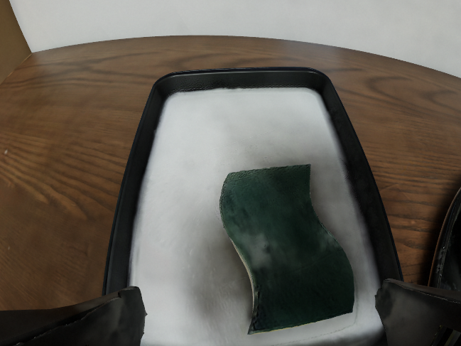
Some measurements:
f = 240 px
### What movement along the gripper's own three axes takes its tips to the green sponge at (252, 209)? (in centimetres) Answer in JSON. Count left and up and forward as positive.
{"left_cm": 0.3, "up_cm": 1.0, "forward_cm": 8.2}

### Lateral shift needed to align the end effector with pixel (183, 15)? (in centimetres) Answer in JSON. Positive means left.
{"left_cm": 11.6}

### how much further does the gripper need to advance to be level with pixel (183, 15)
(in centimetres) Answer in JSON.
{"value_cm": 31.4}

